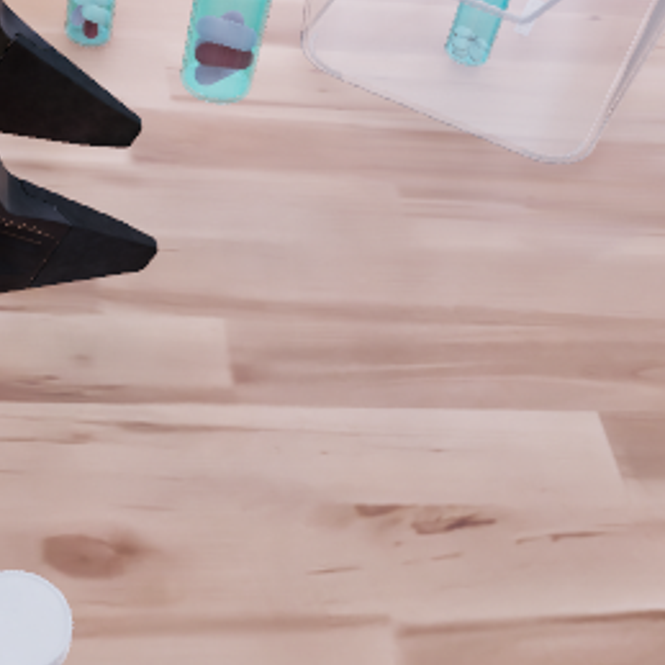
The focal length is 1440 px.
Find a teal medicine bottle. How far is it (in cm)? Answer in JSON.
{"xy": [211, 57], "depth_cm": 42.0}
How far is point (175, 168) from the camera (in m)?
0.622
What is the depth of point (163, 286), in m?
0.571
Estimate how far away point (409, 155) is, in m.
0.652
